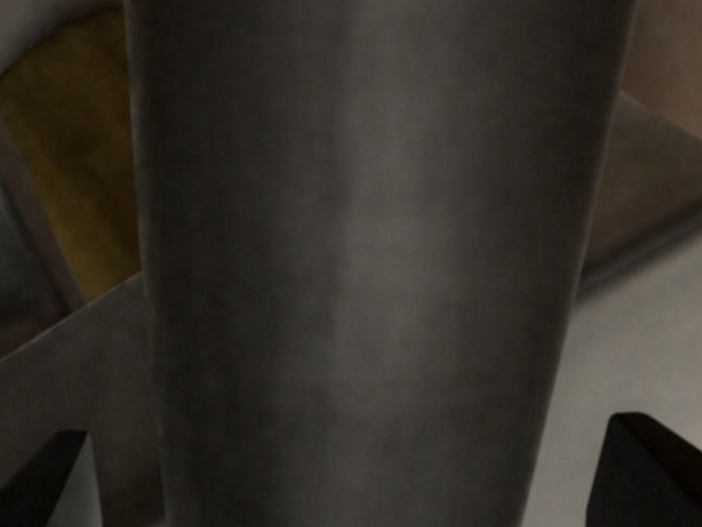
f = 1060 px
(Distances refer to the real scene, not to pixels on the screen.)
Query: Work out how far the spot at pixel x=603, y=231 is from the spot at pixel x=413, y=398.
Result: 6cm
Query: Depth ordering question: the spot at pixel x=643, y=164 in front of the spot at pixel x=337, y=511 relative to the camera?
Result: no
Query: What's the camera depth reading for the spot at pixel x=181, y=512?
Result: 9cm
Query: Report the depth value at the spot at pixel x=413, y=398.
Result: 7cm
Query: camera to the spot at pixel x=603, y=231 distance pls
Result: 13cm
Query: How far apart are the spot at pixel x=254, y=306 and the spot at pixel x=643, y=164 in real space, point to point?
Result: 8cm
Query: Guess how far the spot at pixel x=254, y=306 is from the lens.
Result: 7cm
